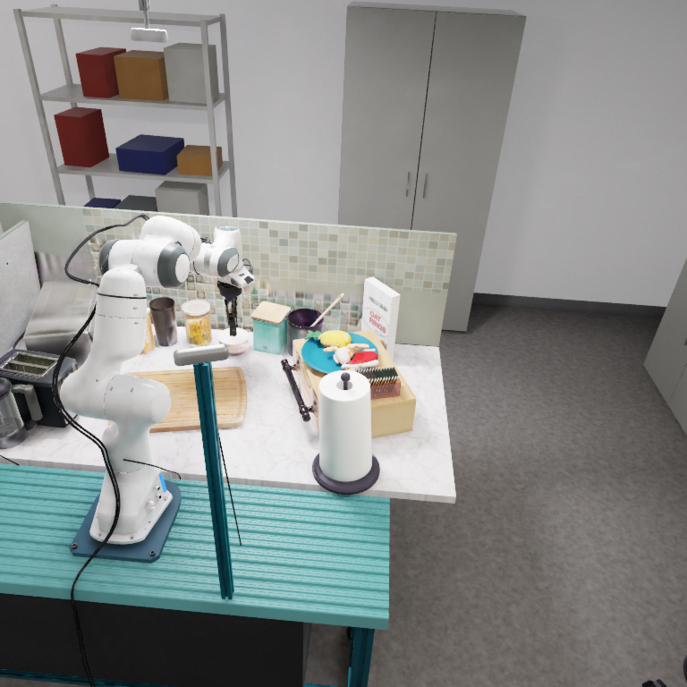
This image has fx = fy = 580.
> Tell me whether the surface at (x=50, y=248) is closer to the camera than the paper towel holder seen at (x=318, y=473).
No.
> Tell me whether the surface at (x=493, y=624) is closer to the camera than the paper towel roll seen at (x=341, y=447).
No.
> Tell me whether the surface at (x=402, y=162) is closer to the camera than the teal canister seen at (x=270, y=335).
No.
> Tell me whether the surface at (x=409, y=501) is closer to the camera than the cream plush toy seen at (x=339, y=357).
No.
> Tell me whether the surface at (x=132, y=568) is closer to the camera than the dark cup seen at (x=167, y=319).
Yes.
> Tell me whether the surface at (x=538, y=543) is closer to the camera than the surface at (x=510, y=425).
Yes.
